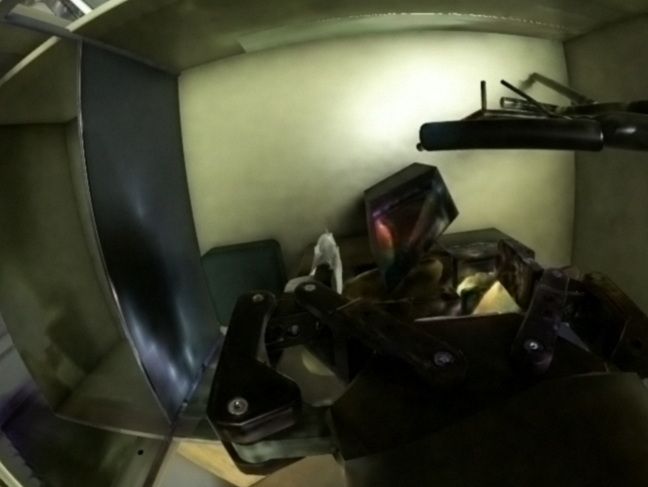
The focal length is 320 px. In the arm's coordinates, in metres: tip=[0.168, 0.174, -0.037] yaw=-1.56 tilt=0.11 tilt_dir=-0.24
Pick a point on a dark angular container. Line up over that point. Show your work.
Dark angular container: at (406, 228)
Going straight down, the gripper lands at: (396, 219)
Offset right in the picture ~ 0.005 m
Offset up in the picture ~ -0.004 m
Picture right, in the arm's axes = (cos(yaw), sin(yaw)) = (cos(-1.56), sin(-1.56)) = (0.011, -1.000)
Picture up, in the arm's axes = (-sin(yaw), cos(yaw)) = (1.000, 0.011)
Move = offset right * picture right + offset up * picture up = 0.005 * (0.011, -1.000) + (-0.004) * (1.000, 0.011) = (-0.004, -0.005) m
New position = tip + move = (0.168, 0.174) + (-0.004, -0.005) = (0.164, 0.169) m
Length of the move = sqrt((-0.004)**2 + (-0.005)**2) = 0.006 m
Lined up already (within 0.02 m)? 0.006 < 0.02, so yes
